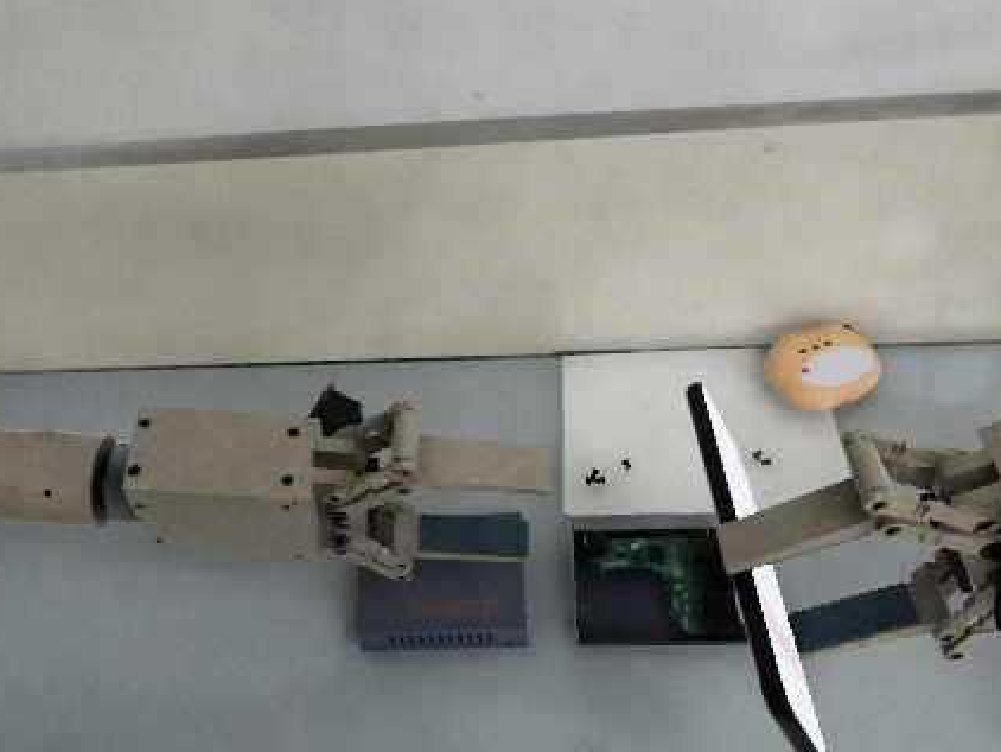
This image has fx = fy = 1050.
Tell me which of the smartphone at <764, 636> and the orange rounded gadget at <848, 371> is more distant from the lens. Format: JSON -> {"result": "orange rounded gadget"}
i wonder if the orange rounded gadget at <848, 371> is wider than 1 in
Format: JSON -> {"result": true}
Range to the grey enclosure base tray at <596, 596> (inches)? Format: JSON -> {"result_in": 23.7}
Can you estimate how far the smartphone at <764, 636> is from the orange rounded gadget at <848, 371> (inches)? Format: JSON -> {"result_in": 11.9}
